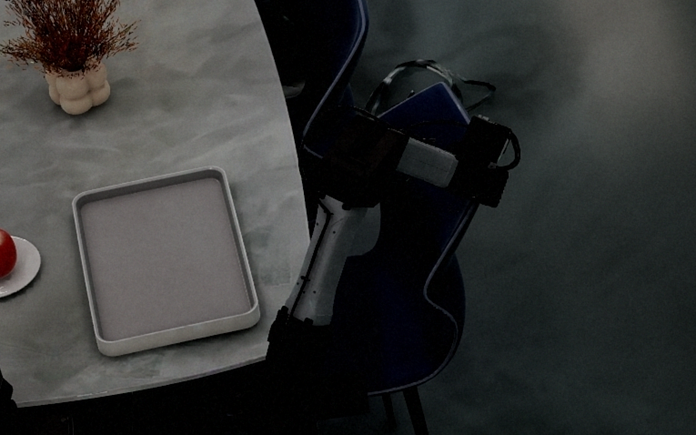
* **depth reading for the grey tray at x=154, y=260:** 14.0 ft
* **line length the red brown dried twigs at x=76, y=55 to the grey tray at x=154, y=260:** 1.5 ft
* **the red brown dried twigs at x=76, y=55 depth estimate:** 14.8 ft
